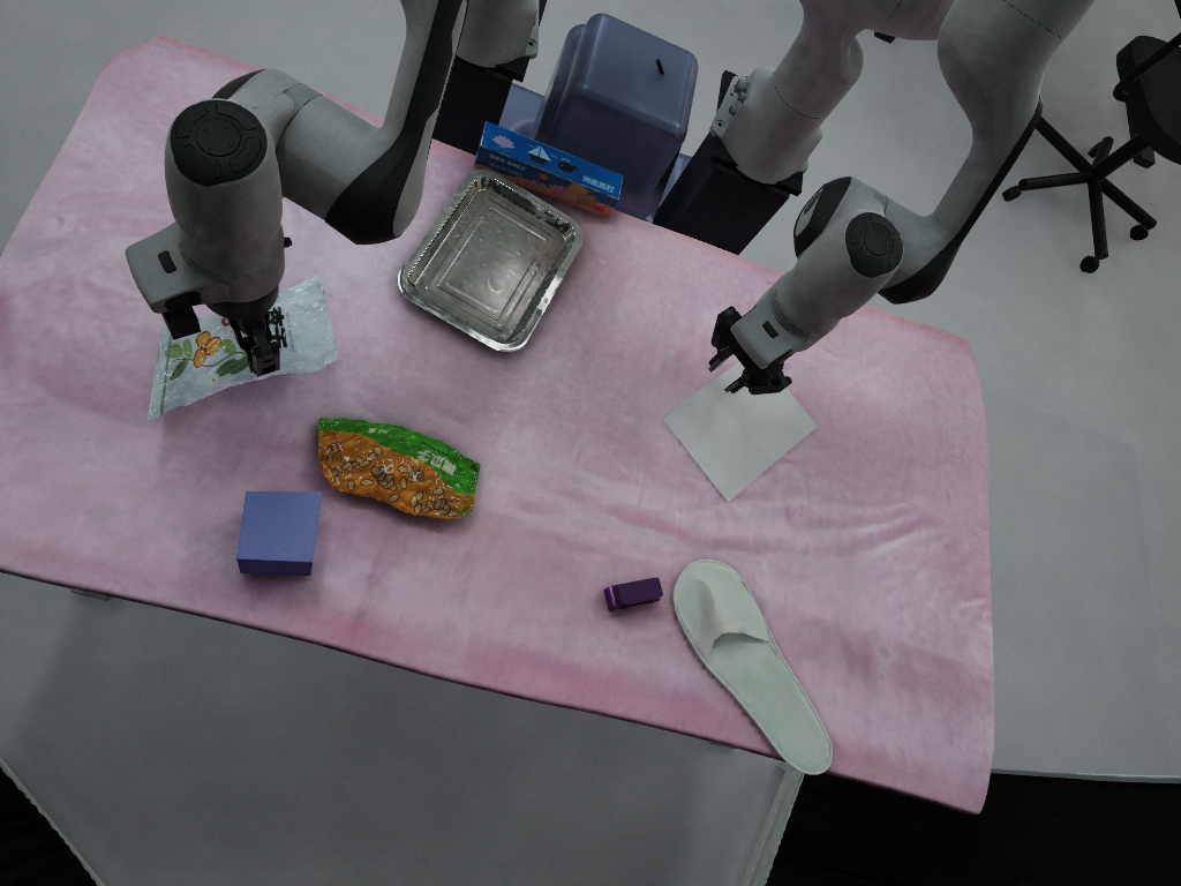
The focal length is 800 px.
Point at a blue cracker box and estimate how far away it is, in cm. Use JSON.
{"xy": [584, 177], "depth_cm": 116.6}
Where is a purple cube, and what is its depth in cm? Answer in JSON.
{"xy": [285, 522], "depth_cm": 84.1}
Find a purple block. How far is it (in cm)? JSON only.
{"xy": [647, 591], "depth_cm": 98.2}
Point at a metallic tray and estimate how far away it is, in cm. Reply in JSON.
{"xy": [481, 267], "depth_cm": 110.9}
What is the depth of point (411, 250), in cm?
108.5
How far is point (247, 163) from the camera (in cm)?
61.1
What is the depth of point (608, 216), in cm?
121.0
